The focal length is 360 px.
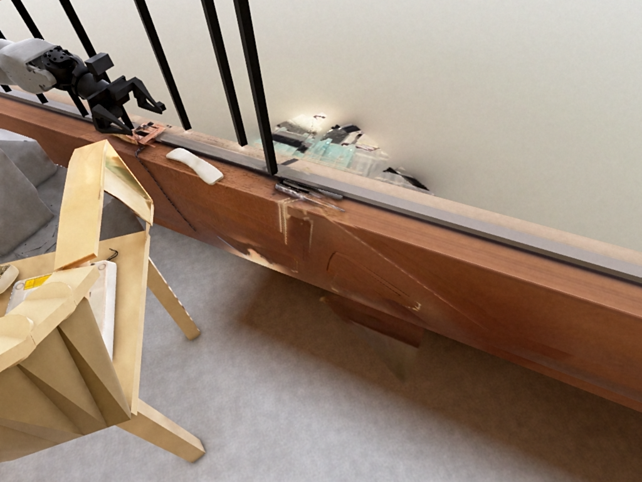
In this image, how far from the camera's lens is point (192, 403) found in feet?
3.056

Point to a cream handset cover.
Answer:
[186, 157]

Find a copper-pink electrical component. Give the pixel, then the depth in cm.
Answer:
(147,137), 101.6 cm

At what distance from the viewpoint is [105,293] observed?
62.1 centimetres

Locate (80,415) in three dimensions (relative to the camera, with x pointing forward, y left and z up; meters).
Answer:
(0.451, 0.304, -0.221)

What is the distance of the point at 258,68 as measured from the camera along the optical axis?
28.17 inches

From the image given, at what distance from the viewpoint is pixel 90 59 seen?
698 mm

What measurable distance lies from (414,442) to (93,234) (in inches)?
32.07

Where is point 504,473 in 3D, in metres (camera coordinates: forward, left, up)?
(0.806, -0.413, -0.524)

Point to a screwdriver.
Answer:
(298, 193)

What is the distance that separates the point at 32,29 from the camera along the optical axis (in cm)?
94.3

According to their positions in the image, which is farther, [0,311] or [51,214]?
[51,214]

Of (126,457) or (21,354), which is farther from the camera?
(126,457)

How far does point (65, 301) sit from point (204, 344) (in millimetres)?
732

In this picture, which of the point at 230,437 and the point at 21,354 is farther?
the point at 230,437

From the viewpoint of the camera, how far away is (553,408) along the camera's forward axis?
886 millimetres

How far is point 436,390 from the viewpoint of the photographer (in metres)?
0.926

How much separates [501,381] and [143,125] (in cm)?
120.8

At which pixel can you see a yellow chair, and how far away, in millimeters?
(95, 392), 455 millimeters

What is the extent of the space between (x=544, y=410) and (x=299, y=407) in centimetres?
60.7

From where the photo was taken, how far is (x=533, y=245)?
0.733 meters
